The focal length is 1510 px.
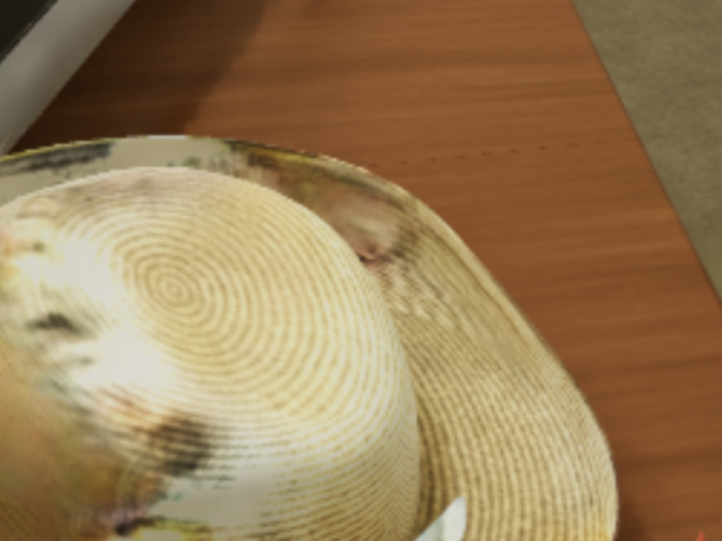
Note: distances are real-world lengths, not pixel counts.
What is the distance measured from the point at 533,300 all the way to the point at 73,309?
0.275 metres

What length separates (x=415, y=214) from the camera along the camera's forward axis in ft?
2.194

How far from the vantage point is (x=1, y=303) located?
0.507 metres

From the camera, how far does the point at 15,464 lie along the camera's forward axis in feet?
1.645

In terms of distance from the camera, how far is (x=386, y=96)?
825 millimetres

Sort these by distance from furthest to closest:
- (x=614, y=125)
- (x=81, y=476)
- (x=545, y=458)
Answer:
(x=614, y=125) → (x=545, y=458) → (x=81, y=476)

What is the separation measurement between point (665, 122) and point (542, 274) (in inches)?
54.91

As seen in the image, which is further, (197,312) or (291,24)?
(291,24)

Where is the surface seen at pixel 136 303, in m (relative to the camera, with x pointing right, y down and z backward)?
(-0.077, 0.011, -0.524)

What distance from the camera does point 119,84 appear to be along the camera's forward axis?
81.9 centimetres

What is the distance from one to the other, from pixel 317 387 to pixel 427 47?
370 mm

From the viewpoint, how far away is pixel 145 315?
52.2 cm

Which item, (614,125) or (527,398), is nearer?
(527,398)

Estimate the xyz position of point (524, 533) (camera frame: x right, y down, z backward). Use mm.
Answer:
(64, 103, -588)

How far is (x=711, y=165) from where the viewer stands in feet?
6.599

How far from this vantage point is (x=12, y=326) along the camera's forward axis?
502 millimetres

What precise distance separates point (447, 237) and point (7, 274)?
0.213 metres

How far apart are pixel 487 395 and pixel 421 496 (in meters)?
0.059

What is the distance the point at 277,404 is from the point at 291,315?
41 mm

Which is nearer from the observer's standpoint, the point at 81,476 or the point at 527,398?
the point at 81,476

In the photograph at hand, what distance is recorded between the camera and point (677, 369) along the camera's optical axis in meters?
0.692

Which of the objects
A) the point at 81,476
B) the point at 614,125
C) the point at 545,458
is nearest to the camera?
the point at 81,476

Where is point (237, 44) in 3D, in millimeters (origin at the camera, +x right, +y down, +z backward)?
(-69, -126, -850)
